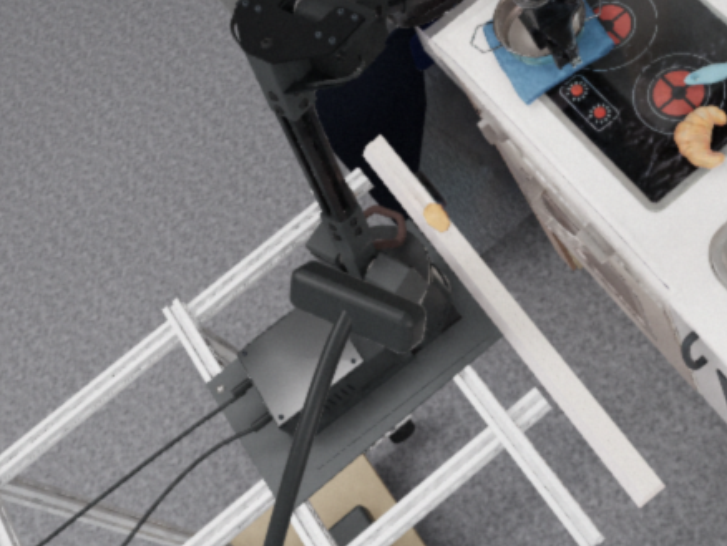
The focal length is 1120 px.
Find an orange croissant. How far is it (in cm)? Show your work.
Position in the image: (686, 136)
Endpoints: (698, 165), (701, 106)
Size in the image = √((701 - 698)² + (165 - 106)²) = 59 px
Real size ≈ 5.9 cm
Distance = focal length × real size / size in the image = 1120 × 5.9 / 59 = 112.0 cm
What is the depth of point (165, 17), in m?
2.22
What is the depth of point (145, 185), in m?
2.04
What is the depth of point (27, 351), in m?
1.95
